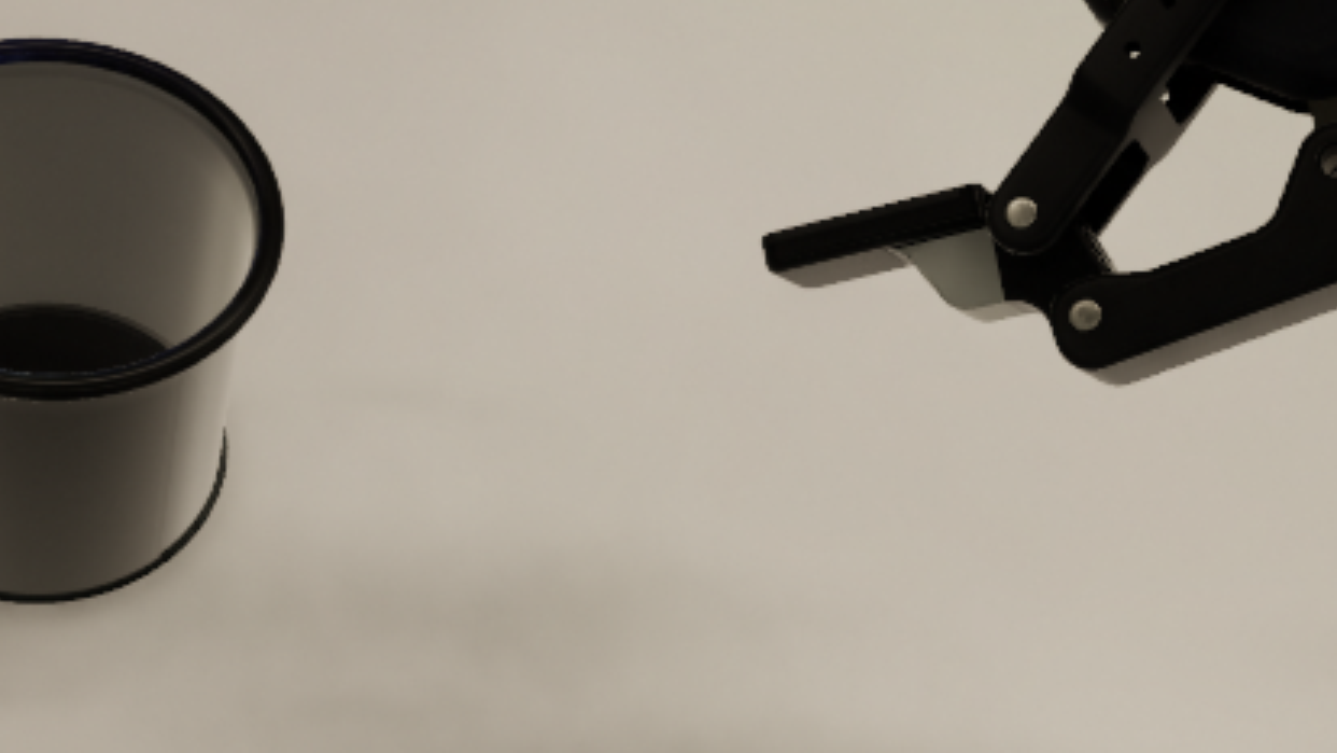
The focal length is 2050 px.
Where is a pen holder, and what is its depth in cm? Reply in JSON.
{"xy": [88, 415], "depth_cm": 41.7}
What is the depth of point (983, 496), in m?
0.583
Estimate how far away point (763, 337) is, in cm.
58.9
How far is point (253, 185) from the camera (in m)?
0.442
